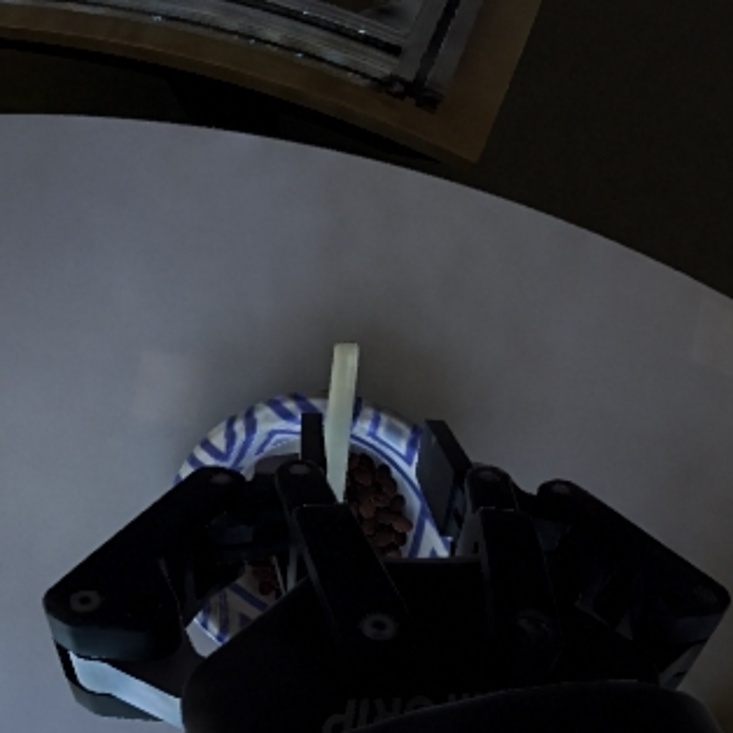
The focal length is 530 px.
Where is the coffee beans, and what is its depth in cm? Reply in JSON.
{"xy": [365, 475], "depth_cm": 27.1}
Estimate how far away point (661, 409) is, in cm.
27.9
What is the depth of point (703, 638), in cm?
8.1
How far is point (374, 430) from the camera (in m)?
0.242
